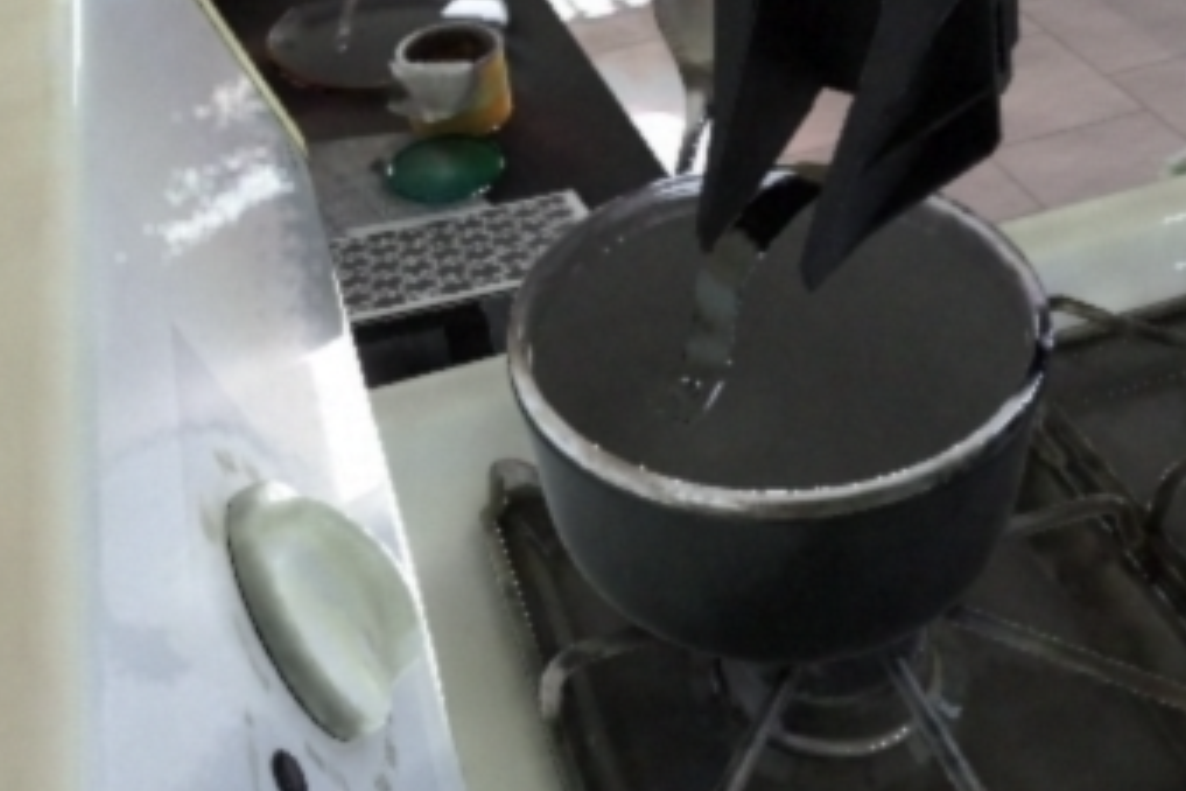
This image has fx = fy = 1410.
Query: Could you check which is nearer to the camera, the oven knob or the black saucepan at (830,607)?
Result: oven knob
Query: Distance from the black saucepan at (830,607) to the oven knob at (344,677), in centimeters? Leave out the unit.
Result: 20.4
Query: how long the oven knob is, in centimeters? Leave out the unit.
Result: 4.8
